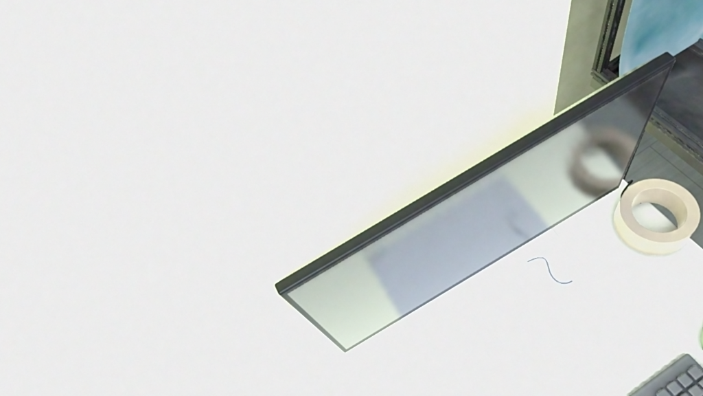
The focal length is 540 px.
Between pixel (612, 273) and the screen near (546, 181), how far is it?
The screen near (546, 181) and pixel (612, 273) are 28.1 cm apart.

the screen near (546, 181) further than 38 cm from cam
yes

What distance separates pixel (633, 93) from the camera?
Pixel (633, 93) has a depth from the camera of 62.2 cm.

